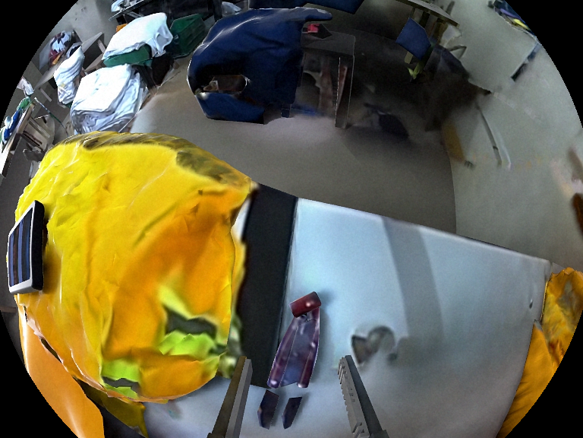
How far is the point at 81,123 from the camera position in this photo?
0.849 m

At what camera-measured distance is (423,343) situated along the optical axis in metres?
0.132

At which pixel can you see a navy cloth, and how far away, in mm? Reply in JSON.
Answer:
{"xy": [253, 51], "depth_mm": 643}

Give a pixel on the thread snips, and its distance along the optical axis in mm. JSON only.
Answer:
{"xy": [288, 366], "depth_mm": 122}

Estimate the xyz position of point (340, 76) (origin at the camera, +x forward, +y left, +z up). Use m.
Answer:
(0.780, -0.221, 0.641)

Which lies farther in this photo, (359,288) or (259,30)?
(259,30)

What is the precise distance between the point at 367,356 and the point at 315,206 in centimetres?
12.8

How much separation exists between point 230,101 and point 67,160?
3.071ft

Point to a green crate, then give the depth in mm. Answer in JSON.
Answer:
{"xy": [146, 49], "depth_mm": 868}

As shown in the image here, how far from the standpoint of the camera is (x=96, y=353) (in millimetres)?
73

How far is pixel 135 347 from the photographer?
8.6 centimetres

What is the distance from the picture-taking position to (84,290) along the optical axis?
83 millimetres

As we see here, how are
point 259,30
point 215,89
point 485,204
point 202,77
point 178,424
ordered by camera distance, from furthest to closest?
point 215,89 → point 202,77 → point 485,204 → point 259,30 → point 178,424

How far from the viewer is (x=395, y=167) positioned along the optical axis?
1.001 m

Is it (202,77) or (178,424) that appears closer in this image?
(178,424)

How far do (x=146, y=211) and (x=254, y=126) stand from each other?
108.1 cm

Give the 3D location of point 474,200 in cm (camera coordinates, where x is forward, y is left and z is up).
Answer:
(77.5, -91.9, 9.4)

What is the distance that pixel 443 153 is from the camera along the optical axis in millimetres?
1046

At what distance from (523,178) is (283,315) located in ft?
3.252

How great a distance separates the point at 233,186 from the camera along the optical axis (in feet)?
0.498
